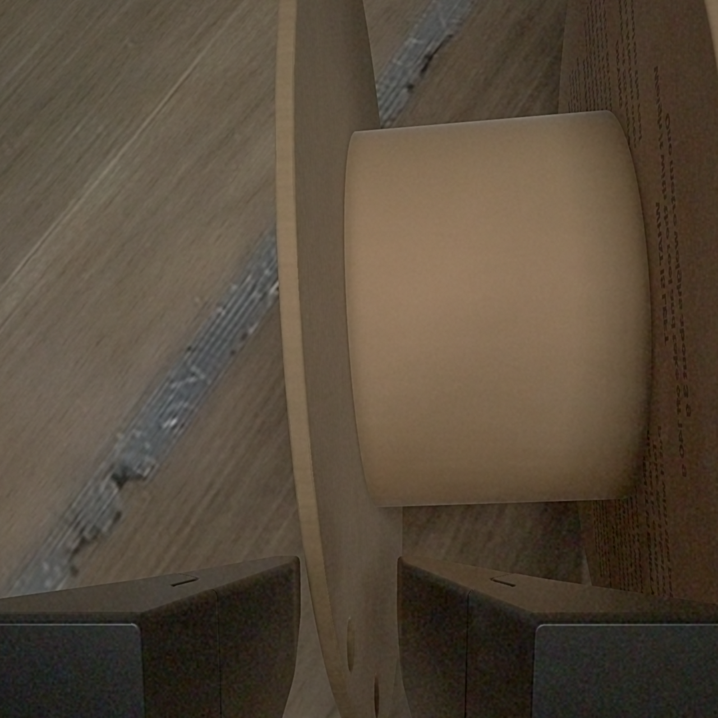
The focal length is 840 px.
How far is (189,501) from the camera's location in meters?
0.310

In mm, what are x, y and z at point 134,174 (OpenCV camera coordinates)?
(-100, -82, 374)

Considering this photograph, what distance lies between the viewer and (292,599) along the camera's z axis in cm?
12.3

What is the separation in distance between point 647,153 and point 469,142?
4.0 cm

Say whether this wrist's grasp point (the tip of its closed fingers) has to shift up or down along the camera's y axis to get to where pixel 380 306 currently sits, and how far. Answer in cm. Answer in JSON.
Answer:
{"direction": "up", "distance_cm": 4.7}

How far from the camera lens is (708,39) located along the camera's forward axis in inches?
4.72

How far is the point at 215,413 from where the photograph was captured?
0.323 metres

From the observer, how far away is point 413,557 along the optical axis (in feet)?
0.437

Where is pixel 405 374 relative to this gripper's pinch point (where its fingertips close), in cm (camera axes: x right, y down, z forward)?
(1.1, -3.3, 3.2)

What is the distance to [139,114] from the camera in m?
0.388

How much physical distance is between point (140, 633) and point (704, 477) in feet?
0.324

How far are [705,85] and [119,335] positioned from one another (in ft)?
0.875

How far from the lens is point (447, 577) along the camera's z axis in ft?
0.325

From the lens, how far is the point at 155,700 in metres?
0.069

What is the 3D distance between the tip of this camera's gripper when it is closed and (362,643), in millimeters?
34

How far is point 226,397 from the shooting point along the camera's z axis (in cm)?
32.5

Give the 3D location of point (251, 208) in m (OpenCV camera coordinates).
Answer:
(-0.046, -0.064, 0.359)

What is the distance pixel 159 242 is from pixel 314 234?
237mm

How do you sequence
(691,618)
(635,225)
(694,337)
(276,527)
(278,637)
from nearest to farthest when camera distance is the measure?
(691,618) < (278,637) < (694,337) < (635,225) < (276,527)

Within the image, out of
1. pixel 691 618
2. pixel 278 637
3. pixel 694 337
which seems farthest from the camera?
pixel 694 337

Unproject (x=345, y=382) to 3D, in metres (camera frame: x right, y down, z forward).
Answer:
(-0.003, 0.005, 0.163)

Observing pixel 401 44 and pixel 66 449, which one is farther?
pixel 401 44

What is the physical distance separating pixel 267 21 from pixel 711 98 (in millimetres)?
321

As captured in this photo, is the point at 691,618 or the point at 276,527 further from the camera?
the point at 276,527

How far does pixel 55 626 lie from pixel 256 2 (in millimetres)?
392

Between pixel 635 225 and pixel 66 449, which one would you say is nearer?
pixel 635 225

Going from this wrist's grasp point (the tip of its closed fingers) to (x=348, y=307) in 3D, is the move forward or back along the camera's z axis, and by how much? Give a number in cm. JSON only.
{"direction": "forward", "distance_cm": 3.2}
